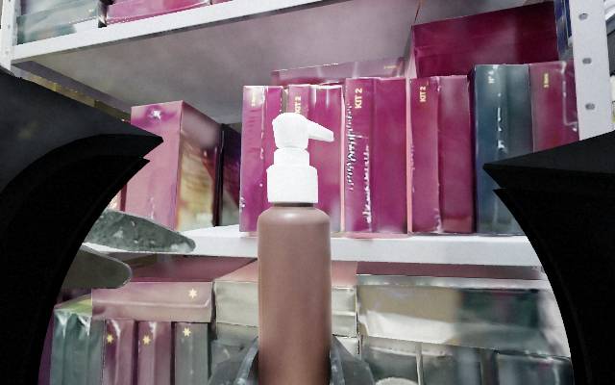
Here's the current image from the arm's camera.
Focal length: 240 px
Teleop check — nudging the hand 0.1 metres forward, would it still be short of the gift box at (117, 373)? Return a boolean. True
I need the distance from the fingertips to the magenta gift box at (380, 120). 0.278 metres
The gift box at (117, 373) is the target. How far do I shift sideways and vertically to align? Left 0.298 metres, down 0.195 metres
